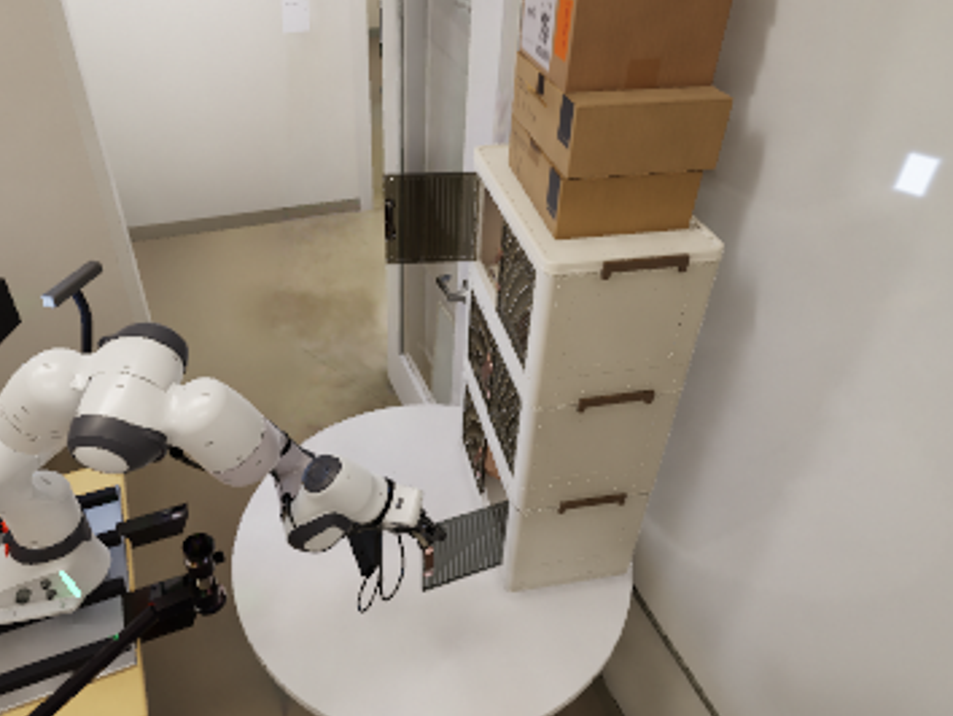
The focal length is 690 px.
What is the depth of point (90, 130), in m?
2.194
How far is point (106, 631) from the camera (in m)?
1.249
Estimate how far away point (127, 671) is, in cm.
120.4
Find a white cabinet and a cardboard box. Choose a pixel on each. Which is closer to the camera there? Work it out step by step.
White cabinet: at (582, 456), depth: about 128.4 cm
Cardboard box: at (682, 1), depth: about 96.1 cm
Depths: 96.1 < 128.4
Closer: cardboard box
